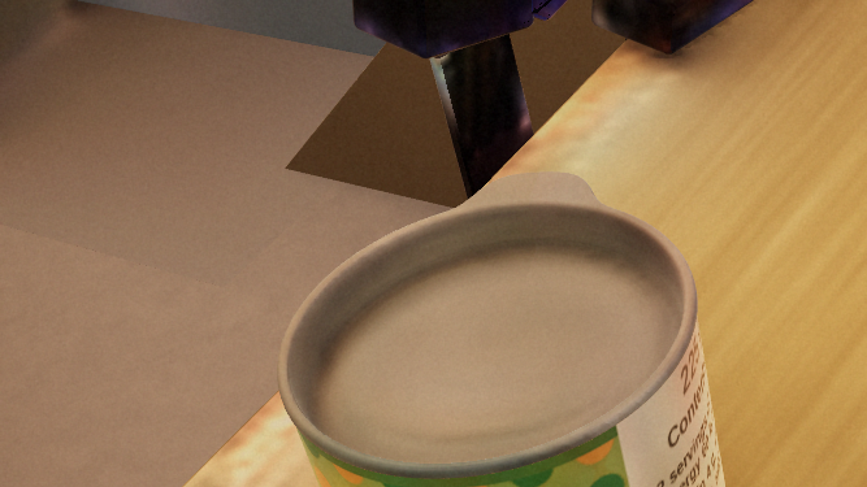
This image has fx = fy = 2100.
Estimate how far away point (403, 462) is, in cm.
29.1
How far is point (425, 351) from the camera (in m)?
0.323
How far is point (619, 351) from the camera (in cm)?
31.3
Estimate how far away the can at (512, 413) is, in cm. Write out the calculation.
True size ≈ 6.0 cm
Edge pixels: (303, 446), (708, 384)
Size in pixels = √((708 - 303)² + (446 - 384)²) = 410 px
Depth = focal length · true size / size in pixels = 2100 · 6.0 / 410 = 30.7 cm
